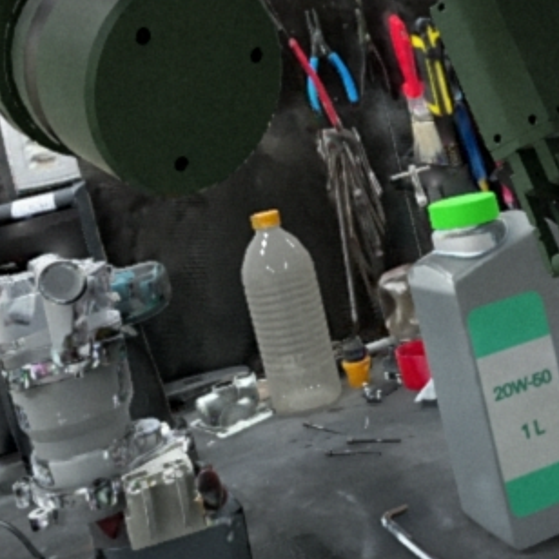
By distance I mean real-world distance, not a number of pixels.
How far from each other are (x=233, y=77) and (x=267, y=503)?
1.547 feet

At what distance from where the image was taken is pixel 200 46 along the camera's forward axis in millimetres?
195

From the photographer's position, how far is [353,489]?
60.9 centimetres

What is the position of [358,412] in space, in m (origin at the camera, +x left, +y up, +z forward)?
(-0.076, -0.129, 0.767)

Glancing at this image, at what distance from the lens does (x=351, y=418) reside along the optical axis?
2.483 ft

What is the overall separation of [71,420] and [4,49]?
0.206 m

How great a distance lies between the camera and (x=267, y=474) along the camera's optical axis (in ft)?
2.194

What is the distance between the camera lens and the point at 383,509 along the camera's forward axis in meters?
0.570

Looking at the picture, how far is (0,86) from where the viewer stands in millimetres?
223

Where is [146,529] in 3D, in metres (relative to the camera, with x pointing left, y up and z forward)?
(0.068, -0.120, 0.373)

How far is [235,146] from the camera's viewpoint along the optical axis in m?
0.218

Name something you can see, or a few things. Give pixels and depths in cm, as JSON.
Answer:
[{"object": "grey oil bottle", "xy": [518, 380], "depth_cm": 47.7}, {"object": "translucent bottle", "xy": [293, 354], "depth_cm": 78.1}]

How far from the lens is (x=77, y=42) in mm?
182

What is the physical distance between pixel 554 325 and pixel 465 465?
110 mm

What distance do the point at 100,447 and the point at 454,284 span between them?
0.230 m
